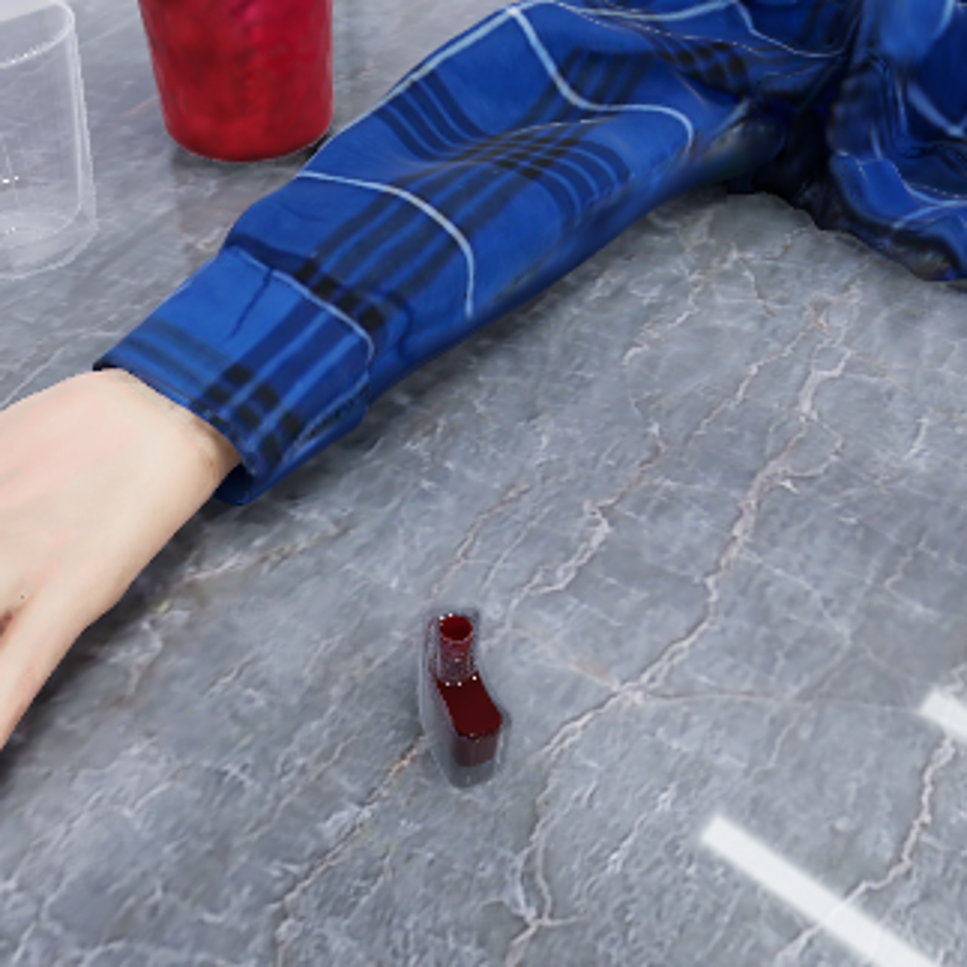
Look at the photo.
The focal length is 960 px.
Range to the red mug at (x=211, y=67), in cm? 41.4 centimetres
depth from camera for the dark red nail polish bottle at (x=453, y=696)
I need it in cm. 22.7 centimetres
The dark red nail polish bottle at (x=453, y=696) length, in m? 0.046 metres
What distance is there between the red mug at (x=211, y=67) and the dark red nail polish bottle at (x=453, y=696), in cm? 32.8 centimetres
